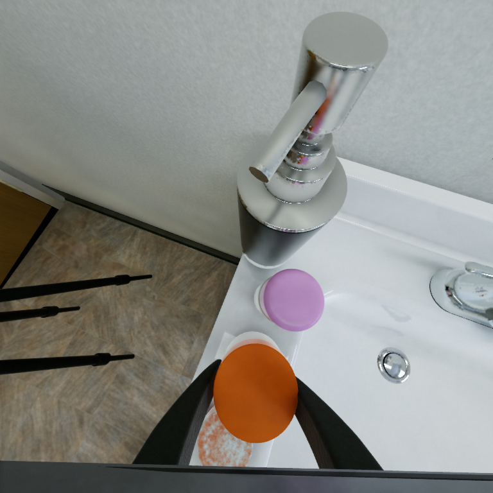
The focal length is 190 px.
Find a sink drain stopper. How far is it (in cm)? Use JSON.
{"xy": [393, 369], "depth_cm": 31.4}
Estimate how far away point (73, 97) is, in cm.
26.8
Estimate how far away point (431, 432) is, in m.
0.29
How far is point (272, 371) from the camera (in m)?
0.13
